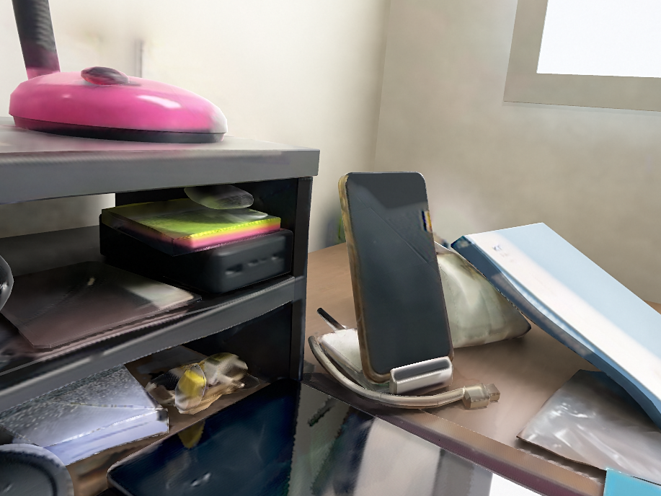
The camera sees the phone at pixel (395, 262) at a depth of 38.9 centimeters.
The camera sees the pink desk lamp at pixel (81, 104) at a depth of 24.6 centimeters.
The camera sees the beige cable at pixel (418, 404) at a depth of 34.8 centimeters.
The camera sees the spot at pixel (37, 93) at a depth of 25.3 centimeters.
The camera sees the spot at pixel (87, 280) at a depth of 29.4 centimeters.
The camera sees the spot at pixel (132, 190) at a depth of 22.4 centimeters.
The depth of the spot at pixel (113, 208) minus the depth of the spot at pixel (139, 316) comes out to 6.7 centimeters.
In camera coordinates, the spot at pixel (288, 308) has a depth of 35.4 centimeters.
